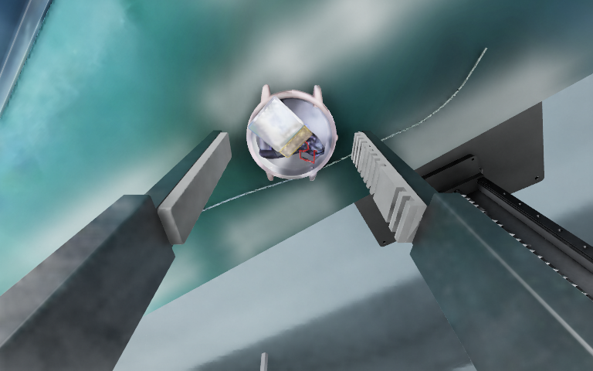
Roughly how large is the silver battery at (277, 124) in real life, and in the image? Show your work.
Real span ≈ 2.4 cm
Opposite edges: (260, 110), (301, 145)
Span in pixels = sqrt((301 - 260)^2 + (145 - 110)^2) = 54 px
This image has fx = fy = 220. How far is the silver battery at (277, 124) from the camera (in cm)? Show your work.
Distance from the camera = focal length * real span / span in pixels = 220 * 2.4 / 54 = 9.8 cm
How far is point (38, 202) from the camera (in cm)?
13.2
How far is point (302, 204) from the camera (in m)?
0.14
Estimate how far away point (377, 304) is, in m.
1.52
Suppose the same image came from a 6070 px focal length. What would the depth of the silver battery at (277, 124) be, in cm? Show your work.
Distance from the camera = focal length * real span / span in pixels = 6070 * 2.4 / 54 = 269.8 cm
